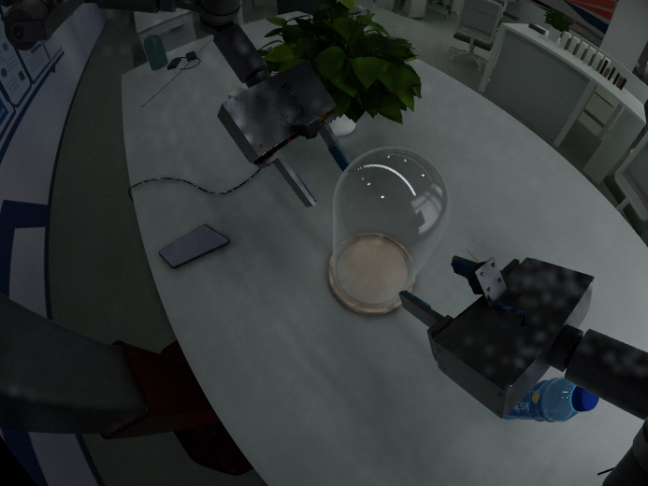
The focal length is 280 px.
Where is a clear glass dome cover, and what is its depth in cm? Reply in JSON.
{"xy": [394, 241], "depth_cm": 28.2}
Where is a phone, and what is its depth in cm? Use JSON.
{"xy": [192, 248], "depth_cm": 52.8}
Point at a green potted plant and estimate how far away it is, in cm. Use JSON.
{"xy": [359, 80], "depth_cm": 46.5}
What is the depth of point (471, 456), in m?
0.32
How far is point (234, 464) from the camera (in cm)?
58.5
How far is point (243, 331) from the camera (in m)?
0.45
